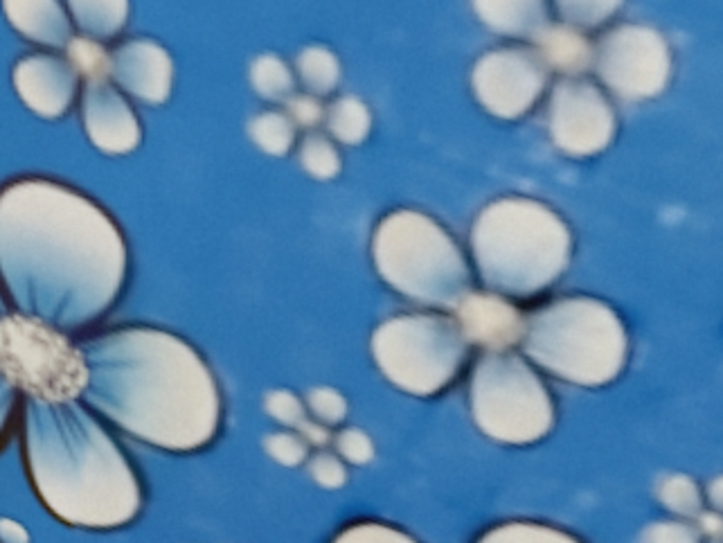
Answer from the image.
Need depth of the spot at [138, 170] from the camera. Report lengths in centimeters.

The depth is 20.7 cm.

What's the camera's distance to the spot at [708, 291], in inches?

Estimated at 7.5 in.

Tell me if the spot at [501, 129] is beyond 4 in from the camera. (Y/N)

Y.

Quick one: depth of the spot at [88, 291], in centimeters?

That's 22.2 cm.

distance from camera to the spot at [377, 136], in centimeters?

19.3 cm, roughly.

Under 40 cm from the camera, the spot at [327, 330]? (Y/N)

Y.

